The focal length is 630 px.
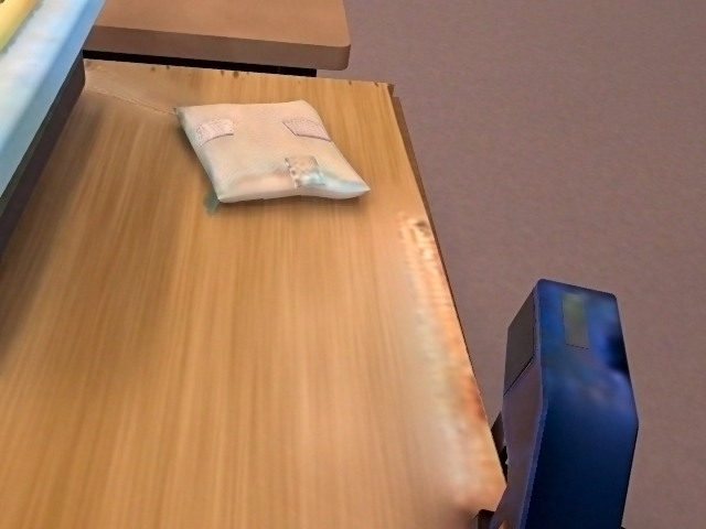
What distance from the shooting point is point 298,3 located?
0.569 m

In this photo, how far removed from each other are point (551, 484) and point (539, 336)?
0.042 metres

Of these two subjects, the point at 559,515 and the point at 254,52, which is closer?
the point at 559,515

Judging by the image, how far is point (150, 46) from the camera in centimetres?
50.1

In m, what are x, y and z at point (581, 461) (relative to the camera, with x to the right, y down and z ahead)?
(0.060, 0.052, 0.164)

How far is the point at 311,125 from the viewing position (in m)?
0.347

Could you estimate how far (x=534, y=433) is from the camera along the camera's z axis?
0.556 feet

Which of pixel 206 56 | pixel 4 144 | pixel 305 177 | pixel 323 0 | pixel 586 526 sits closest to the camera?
pixel 586 526

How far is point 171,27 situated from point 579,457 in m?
0.462

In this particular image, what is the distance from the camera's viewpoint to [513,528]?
17.0cm

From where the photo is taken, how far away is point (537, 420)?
169 millimetres

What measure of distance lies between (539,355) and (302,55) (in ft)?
1.321

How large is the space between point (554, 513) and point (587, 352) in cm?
4.6

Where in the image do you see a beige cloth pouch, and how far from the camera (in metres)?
[308,162], 0.313 metres

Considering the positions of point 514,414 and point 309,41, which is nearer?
point 514,414

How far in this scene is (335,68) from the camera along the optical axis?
1.731ft

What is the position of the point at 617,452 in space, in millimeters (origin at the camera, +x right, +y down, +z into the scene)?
(69, 49, 164)

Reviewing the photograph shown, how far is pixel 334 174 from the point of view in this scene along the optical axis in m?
0.316
